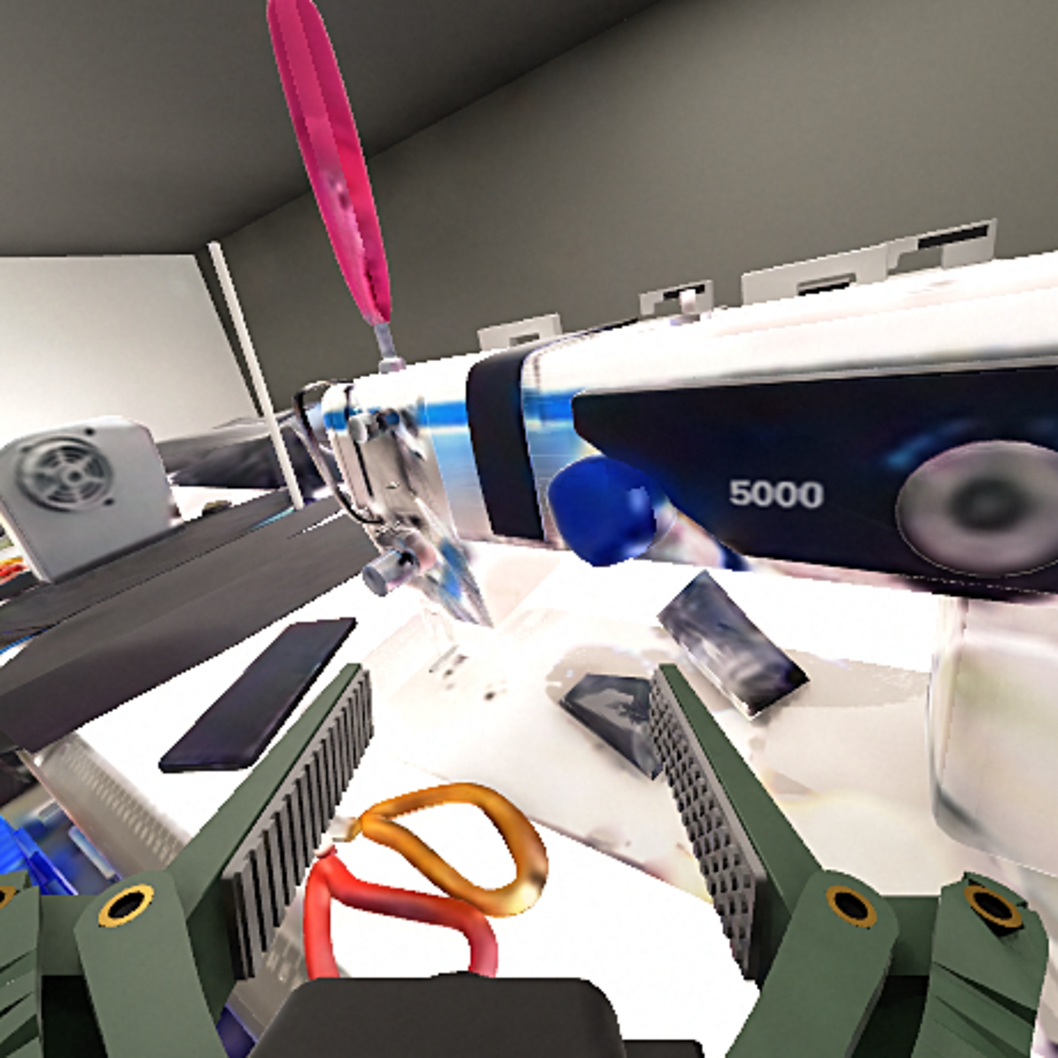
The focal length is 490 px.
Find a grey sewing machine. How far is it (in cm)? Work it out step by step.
Position in the image: (72, 483)
Opposite edges: (37, 429), (70, 580)
Size in pixels = √((70 − 37)² + (580 − 429)²) = 155 px
Physical size ≈ 21.8 cm
Depth = focal length × physical size / size in pixels = 490 × 21.8 / 155 = 68.9 cm
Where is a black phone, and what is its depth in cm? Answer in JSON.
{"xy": [244, 719], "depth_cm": 37.0}
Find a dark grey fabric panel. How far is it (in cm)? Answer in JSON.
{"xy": [99, 689], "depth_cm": 44.9}
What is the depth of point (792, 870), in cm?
7.9
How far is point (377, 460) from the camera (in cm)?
29.4
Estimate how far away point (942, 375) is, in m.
0.13
